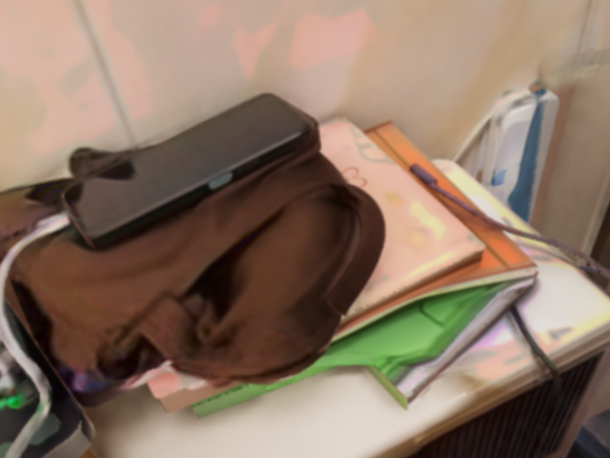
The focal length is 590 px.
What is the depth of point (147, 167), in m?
0.398
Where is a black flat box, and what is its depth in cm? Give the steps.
Pixel: (196, 164)
Opposite edges: (78, 227), (307, 114)
Size in the image = √((307 − 78)² + (227 − 114)²) = 255 px
Physical size ≈ 17.0 cm
Depth = focal length × physical size ÷ size in the image = 590 × 17.0 ÷ 255 = 39.3 cm
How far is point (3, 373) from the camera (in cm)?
33.1
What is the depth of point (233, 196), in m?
0.398
